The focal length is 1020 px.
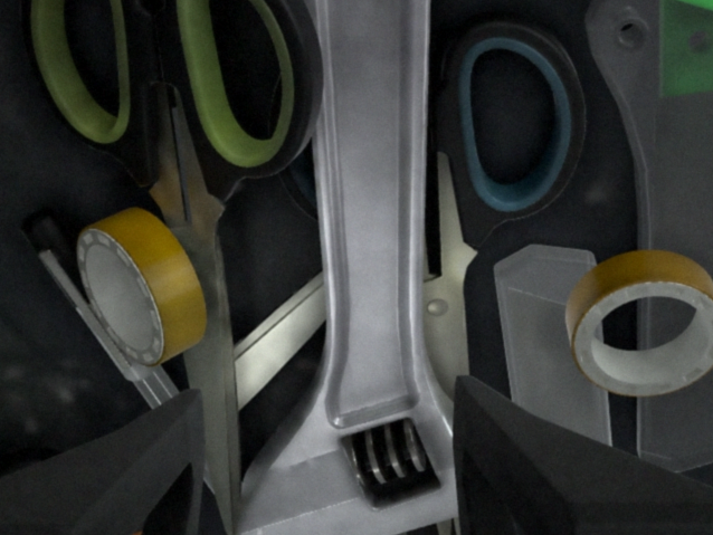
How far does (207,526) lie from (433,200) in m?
0.13

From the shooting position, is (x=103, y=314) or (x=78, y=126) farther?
(x=103, y=314)

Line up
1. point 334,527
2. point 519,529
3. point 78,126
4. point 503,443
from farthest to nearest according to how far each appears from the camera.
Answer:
point 519,529 → point 334,527 → point 78,126 → point 503,443

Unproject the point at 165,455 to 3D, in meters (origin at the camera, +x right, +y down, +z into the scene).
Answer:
(-0.028, 0.027, 0.149)

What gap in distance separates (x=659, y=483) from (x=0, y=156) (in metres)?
0.18

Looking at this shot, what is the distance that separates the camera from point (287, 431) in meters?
0.26

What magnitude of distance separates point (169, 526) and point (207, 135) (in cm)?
8.0

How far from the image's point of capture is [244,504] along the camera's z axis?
26.4cm

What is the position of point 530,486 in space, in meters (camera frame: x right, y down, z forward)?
(0.020, 0.026, 0.120)

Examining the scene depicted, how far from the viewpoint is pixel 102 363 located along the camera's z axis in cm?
27.0

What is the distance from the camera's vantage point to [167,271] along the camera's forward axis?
0.22 m

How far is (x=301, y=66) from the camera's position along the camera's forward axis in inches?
7.44

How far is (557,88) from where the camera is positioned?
212 millimetres

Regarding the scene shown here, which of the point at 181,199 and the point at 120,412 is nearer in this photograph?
the point at 181,199

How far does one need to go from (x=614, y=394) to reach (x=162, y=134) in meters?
0.14

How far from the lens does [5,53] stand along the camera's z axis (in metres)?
0.22

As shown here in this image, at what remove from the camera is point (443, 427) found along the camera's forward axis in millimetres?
249

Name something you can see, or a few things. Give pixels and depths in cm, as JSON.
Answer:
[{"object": "green handled scissors", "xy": [188, 50], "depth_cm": 19.6}, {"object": "small tape roll", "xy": [148, 323], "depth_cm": 24.4}, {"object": "blue handled scissors", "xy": [463, 225], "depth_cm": 23.4}, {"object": "cutter knife", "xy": [688, 173], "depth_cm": 22.2}]
